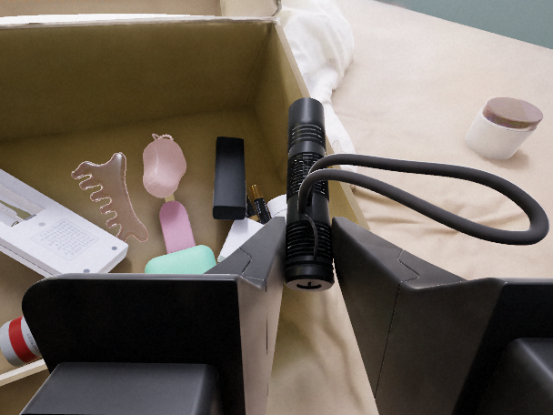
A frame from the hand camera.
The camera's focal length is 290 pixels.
Seen from the camera, the black gold battery at [263, 220] lies at a depth of 0.262 m.
Of the black cylinder at [309, 163] and the pink rounded bar at [181, 240], the one nearer the lens is the black cylinder.
The straight-line distance between the pink massage comb at [110, 178] and the black gold battery at [263, 220] is 0.134 m.
Measured point to point, the pink rounded bar at [181, 240] and the black rectangular box at [231, 206] are 0.054 m apart.
Between pixel [85, 108] and pixel [412, 308], the one closer to the camera is pixel [412, 308].
